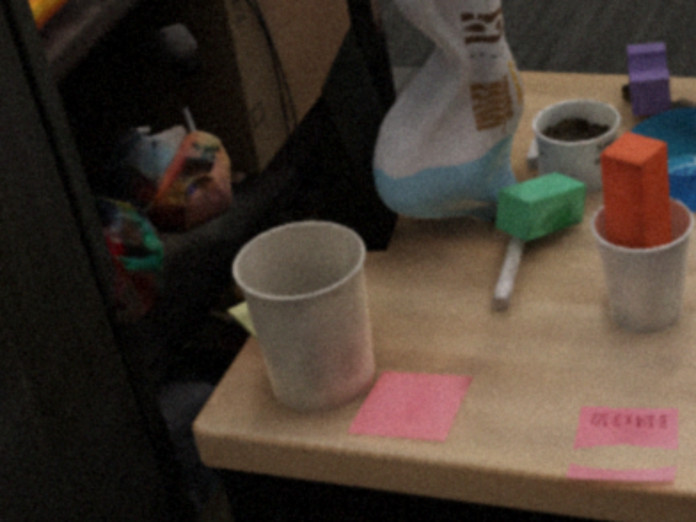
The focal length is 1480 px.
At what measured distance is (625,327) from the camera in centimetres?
117.2

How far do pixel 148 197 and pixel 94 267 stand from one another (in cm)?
15.2

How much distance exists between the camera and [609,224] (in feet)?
3.719

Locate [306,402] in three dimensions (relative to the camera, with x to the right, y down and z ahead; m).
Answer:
(-0.032, 0.108, 1.150)

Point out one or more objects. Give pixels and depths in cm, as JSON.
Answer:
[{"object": "white cup", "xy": [304, 340], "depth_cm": 110.8}, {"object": "pink paper note", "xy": [435, 402], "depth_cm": 113.9}]

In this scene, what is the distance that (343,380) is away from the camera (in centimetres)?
114.0

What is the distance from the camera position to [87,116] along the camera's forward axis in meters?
1.972

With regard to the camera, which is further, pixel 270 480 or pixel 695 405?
pixel 270 480

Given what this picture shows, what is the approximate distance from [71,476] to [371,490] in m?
0.444

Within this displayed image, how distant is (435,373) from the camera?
1.170 m

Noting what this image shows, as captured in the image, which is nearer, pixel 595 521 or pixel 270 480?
pixel 595 521

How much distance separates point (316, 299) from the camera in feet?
3.563

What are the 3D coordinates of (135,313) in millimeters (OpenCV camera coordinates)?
(-225, 55, 1594)

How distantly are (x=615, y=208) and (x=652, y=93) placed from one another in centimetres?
31.8

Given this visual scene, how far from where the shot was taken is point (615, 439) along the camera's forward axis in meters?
1.073

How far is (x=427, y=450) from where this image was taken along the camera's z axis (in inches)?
43.25

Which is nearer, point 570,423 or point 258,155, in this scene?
point 570,423

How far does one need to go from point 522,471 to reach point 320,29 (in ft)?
3.605
